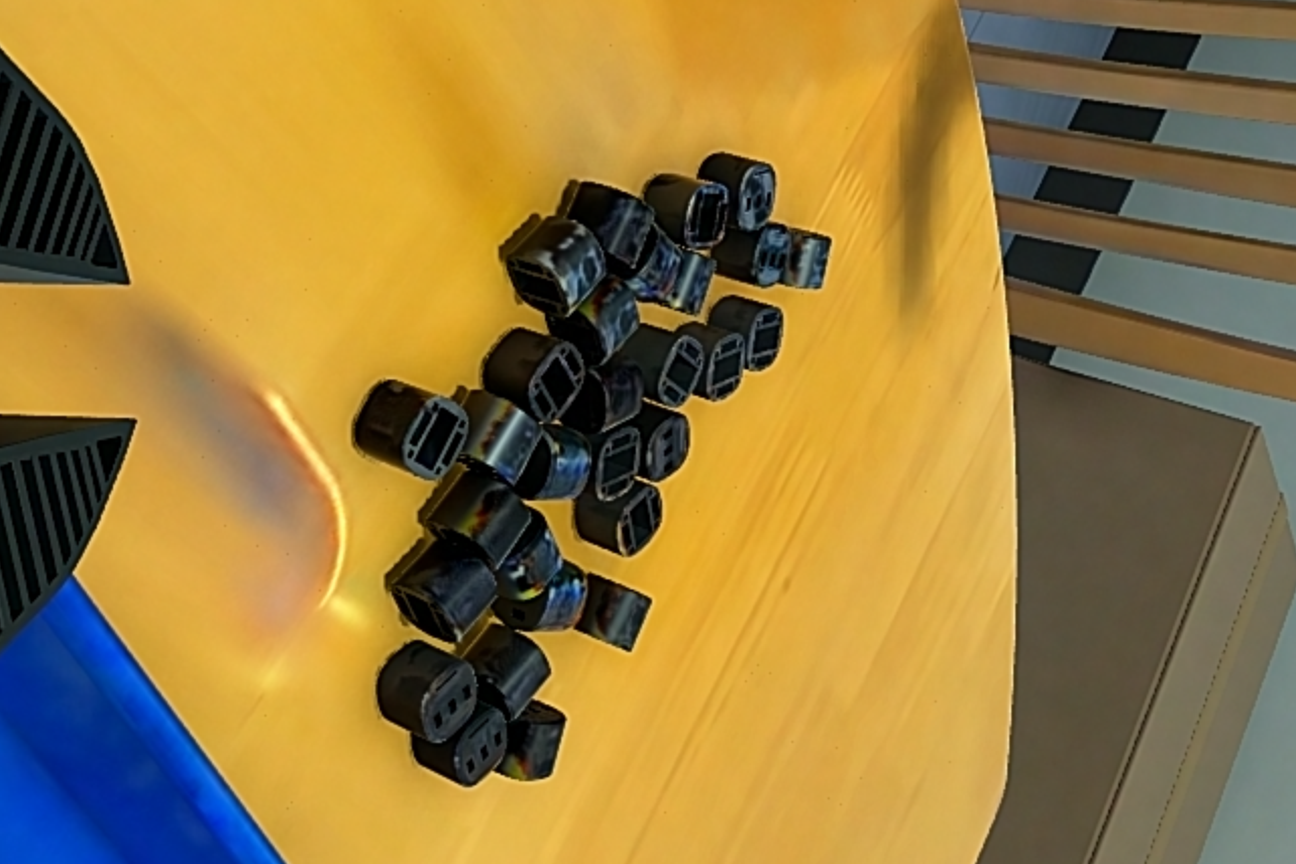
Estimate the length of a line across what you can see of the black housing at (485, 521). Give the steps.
Physical size ≈ 1.7 cm
Edge pixels: (444, 494), (516, 542)
Size in the image = √((516 - 444)² + (542 - 494)²) = 87 px
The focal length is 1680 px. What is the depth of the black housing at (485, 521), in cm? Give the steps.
Distance from the camera = focal length · physical size / size in the image = 1680 · 1.7 / 87 = 32.8 cm
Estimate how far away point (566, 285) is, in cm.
32.5
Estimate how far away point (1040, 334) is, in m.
1.110
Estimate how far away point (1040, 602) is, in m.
1.625
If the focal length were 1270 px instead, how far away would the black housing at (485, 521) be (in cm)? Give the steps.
Distance from the camera = focal length · physical size / size in the image = 1270 · 1.7 / 87 = 24.8 cm
